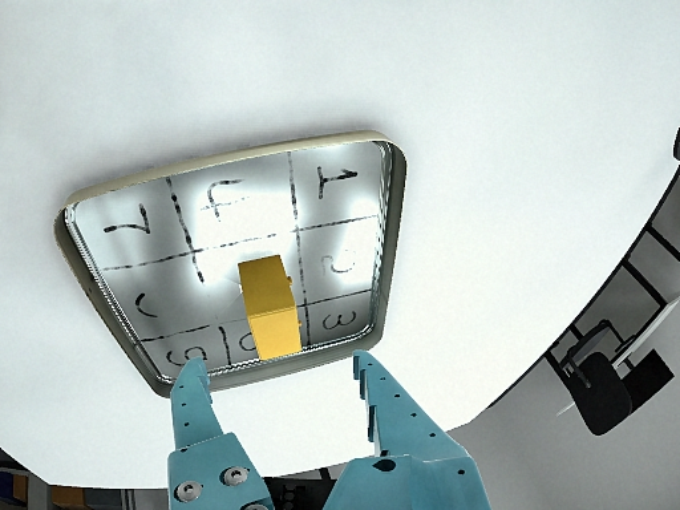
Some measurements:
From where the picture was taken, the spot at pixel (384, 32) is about 13 centimetres away.
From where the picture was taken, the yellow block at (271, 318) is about 16 centimetres away.
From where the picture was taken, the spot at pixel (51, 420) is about 22 centimetres away.
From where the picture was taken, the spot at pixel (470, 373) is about 45 centimetres away.
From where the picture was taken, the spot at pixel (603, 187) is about 27 centimetres away.
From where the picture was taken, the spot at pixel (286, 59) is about 12 centimetres away.
